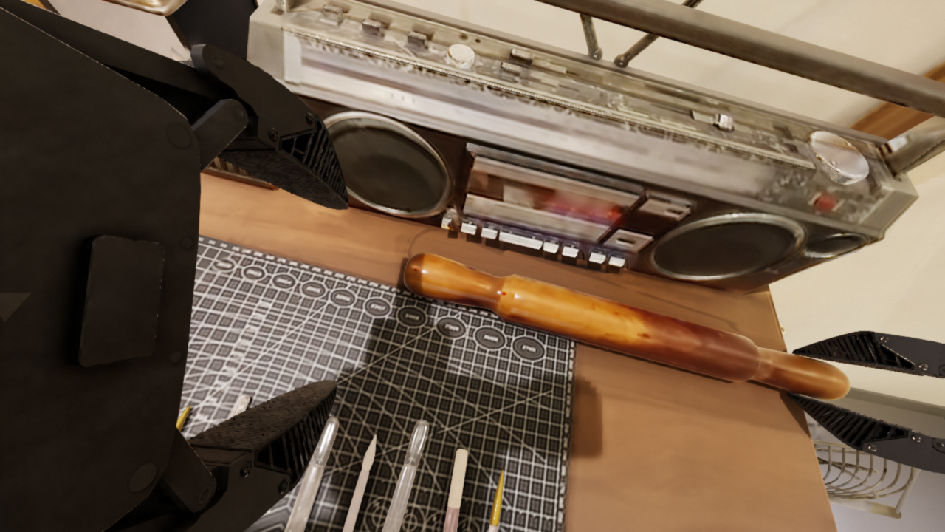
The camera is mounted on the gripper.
lateral and vertical TCP move to the wooden rolling pin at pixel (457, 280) (meters; use signs: + is right and up):
(+0.055, +0.010)
closest to end effector among the spot at pixel (582, 304) and the grey boombox radio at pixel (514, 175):
grey boombox radio
TCP to the wooden rolling pin along tool axis (meters):
0.069
lateral correction for the spot at pixel (410, 423) (meters; count right as positive):
+0.021
